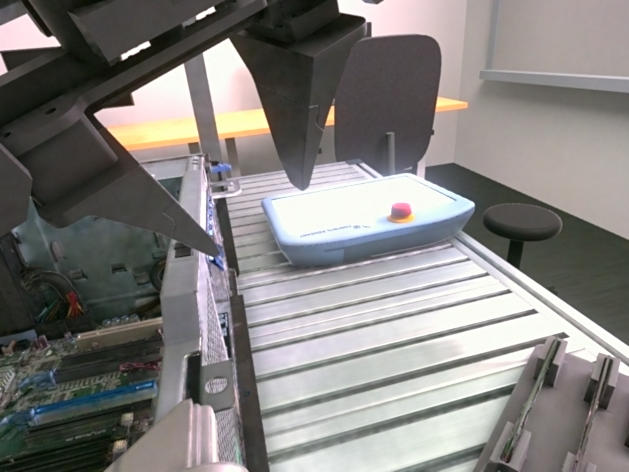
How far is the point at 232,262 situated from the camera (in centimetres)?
50.8

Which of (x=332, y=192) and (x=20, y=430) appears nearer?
(x=20, y=430)

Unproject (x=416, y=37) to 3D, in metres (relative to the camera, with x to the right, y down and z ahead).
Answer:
(0.389, -0.755, 1.468)

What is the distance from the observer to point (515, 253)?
1.458 meters

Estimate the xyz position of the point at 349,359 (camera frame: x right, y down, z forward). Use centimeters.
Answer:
(3.5, 12.3, 38.7)

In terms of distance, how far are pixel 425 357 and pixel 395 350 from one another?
3.0 centimetres

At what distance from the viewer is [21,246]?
0.367 metres

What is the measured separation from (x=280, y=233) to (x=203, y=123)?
41.2 cm

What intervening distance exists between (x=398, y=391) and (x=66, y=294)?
331 millimetres

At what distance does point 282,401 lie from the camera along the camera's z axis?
334mm

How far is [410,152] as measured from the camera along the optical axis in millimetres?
1744

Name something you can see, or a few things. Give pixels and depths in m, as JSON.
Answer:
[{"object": "teach pendant", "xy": [438, 214], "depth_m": 0.536}, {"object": "green ram stick", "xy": [599, 385], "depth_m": 0.279}, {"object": "stool", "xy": [526, 227], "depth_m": 1.322}]

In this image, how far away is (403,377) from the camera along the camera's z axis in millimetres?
360

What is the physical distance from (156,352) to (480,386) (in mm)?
288

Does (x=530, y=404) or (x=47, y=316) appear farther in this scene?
(x=47, y=316)

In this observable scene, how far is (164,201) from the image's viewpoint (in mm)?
124

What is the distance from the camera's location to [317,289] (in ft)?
1.594

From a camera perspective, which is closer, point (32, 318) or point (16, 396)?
point (16, 396)
